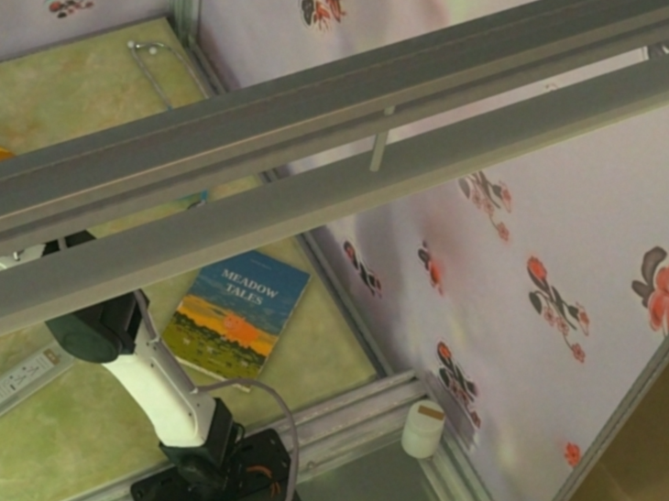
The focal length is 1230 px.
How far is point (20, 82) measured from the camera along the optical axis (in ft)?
6.115

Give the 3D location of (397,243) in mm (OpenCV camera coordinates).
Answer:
(81, -9, 1596)

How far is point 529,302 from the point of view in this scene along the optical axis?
1.339 m

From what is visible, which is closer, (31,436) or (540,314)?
(540,314)

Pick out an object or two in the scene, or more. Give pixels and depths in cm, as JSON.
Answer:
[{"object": "white pill bottle", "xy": [424, 446], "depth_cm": 156.3}]

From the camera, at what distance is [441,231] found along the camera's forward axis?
1473 mm

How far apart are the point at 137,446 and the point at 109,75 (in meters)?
0.628

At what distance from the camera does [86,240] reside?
3.957 ft

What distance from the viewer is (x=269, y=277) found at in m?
1.711

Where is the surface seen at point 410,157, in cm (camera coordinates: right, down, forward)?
(4.0, -4.9, 65.8)

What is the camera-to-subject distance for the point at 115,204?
559 millimetres

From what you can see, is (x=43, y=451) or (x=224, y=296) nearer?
(x=43, y=451)

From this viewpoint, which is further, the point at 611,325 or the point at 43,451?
the point at 43,451

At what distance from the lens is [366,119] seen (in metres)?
0.612

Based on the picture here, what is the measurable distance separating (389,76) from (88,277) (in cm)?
17.7

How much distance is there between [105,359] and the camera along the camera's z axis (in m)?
1.231

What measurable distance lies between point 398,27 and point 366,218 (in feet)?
1.090

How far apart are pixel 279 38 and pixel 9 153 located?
42.4 centimetres
